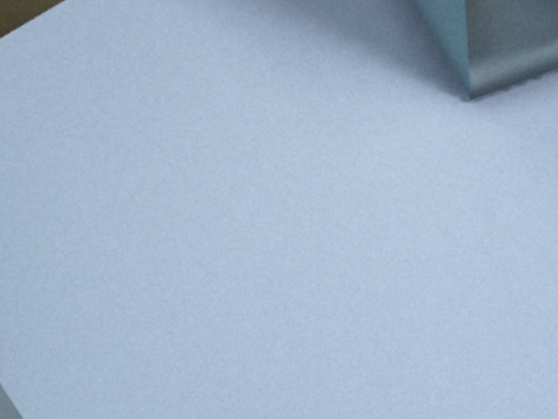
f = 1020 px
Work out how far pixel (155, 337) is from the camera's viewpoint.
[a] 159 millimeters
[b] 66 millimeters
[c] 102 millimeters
a
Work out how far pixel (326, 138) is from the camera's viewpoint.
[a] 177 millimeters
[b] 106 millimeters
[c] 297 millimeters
a
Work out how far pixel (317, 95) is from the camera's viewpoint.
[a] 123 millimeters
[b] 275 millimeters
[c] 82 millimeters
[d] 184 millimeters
d
